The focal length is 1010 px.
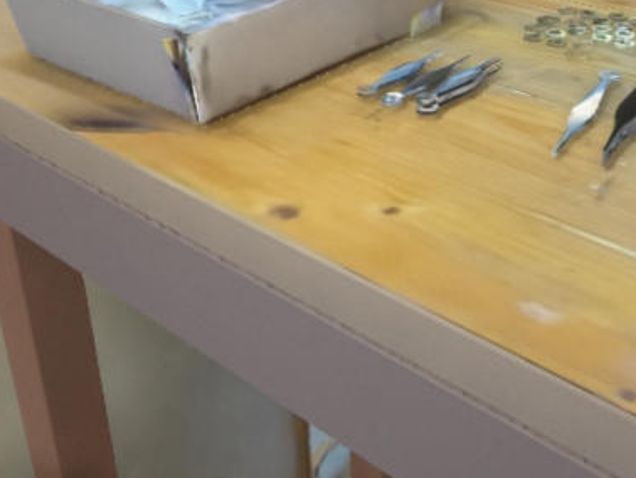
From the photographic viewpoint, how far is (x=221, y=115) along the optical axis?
0.478 m

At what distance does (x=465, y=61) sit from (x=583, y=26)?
0.092m

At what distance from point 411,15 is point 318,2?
8.1 cm

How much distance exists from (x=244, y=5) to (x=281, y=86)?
49mm

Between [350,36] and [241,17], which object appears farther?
[350,36]

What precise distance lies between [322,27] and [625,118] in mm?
159

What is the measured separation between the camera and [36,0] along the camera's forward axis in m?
0.518

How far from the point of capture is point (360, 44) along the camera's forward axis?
1.765ft

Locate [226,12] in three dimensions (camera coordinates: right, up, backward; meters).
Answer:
(-0.046, 0.114, -0.504)

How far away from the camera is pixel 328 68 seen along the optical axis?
0.525 m

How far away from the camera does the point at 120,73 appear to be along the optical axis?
0.499 metres

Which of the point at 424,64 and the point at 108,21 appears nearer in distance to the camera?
the point at 108,21

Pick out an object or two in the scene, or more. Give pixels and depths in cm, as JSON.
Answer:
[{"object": "cardboard parts box", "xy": [337, 17], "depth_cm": 51.6}]

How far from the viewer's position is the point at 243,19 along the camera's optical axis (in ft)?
1.531

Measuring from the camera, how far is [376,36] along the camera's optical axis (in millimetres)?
545

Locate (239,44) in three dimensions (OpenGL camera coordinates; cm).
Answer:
(-3.7, 9.1, -47.1)

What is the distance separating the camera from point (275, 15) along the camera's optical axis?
482 millimetres

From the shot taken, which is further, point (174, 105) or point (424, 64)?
point (424, 64)
